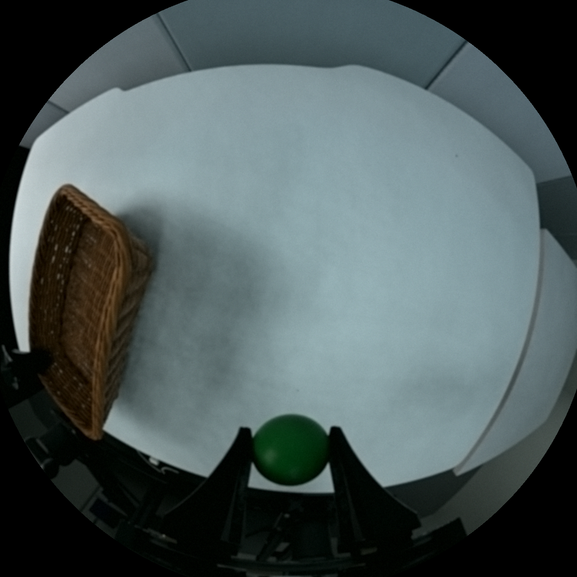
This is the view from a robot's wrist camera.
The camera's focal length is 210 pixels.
distance from the brown wicker basket located at [130, 255] to the spot at [120, 396] is roughly 0.28 meters
Judging by eye, the brown wicker basket located at [130, 255] is 0.13 meters from the camera.
The camera depth at the green ball located at [299, 450] is 0.07 meters.
The z-distance from the camera to the spot at [101, 156] is 0.19 meters.
The distance from the spot at [466, 319] to the green ball located at [299, 450] is 0.28 meters.
From where the picture was taken, the spot at [466, 319] is about 0.22 meters away.
Checking the spot at [272, 248] against the spot at [457, 426], the one with less depth is the spot at [272, 248].
